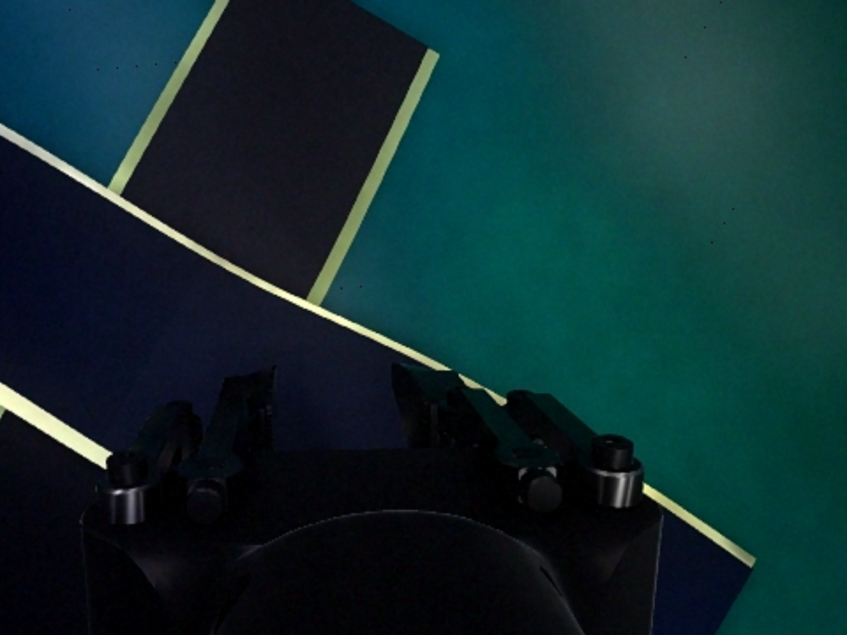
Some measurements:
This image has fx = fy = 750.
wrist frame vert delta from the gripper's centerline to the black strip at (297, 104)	up 85 millimetres
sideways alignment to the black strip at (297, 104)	left 11 millimetres
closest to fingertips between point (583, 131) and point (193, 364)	point (193, 364)
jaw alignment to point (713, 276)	right 142 millimetres, up 23 millimetres
